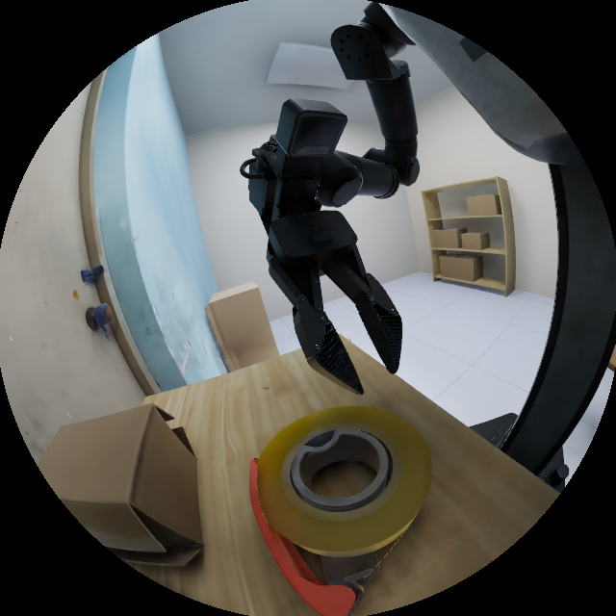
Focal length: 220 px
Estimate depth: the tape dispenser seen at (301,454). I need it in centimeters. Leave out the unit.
14.1
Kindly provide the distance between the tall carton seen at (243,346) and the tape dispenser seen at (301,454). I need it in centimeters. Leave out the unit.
147.9
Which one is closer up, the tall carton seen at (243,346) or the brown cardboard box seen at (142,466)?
brown cardboard box
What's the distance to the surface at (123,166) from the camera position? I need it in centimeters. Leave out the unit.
38.9
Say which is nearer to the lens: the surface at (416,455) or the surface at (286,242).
surface at (416,455)
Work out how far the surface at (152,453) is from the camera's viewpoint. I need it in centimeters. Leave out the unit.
11.7
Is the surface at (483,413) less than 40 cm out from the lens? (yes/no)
no
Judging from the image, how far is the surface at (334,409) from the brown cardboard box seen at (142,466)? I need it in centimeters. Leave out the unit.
17.5
